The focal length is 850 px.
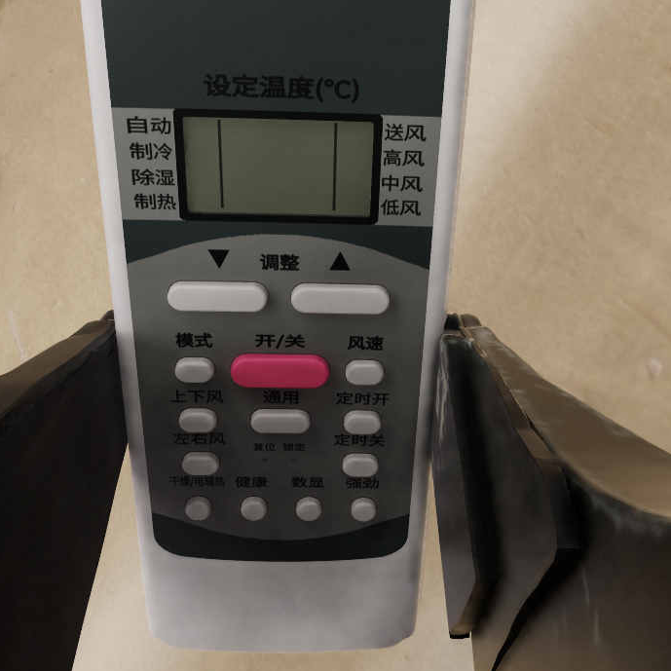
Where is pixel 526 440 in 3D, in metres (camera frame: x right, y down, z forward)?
(0.020, 0.011, 0.091)

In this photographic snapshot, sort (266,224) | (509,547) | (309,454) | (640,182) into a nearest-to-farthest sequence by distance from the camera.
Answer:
(509,547), (266,224), (309,454), (640,182)

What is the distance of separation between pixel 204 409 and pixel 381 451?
3.0 cm

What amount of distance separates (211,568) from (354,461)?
1.45 inches

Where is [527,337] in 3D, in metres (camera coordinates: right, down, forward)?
(0.056, 0.000, 0.245)

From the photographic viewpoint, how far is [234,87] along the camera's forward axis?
0.112m

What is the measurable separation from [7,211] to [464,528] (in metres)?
0.256

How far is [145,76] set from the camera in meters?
0.112

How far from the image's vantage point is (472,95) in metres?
0.265

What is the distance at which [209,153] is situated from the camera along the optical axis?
0.387 ft

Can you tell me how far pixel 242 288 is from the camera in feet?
0.416

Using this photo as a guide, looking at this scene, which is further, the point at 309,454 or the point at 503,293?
the point at 503,293

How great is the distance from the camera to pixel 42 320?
0.301 metres

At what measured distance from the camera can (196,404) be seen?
140mm

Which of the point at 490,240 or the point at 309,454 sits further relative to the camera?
the point at 490,240

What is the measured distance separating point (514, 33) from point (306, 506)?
183 mm

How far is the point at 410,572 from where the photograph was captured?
16.1 cm

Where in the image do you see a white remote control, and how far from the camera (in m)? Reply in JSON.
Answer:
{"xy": [306, 260], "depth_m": 0.126}
